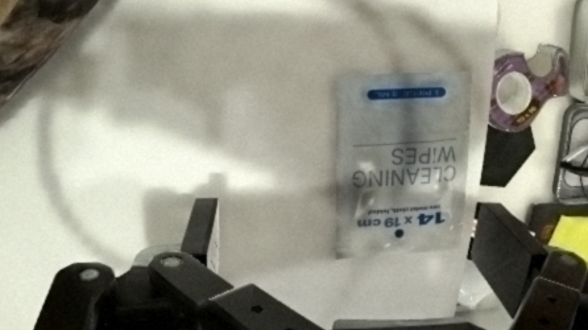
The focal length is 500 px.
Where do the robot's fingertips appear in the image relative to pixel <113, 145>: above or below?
Below.
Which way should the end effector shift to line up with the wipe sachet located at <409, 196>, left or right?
Right.
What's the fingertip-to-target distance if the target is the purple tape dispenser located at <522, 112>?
About 21.6 cm.
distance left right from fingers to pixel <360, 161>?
1.0 cm right.
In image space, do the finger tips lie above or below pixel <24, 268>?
Above.
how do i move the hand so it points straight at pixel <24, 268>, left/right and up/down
14.3 cm left, 5.0 cm down.
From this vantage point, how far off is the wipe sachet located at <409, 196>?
About 20.3 cm.
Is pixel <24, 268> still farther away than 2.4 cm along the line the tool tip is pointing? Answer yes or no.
Yes.
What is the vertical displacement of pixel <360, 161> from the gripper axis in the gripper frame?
0.5 cm up.
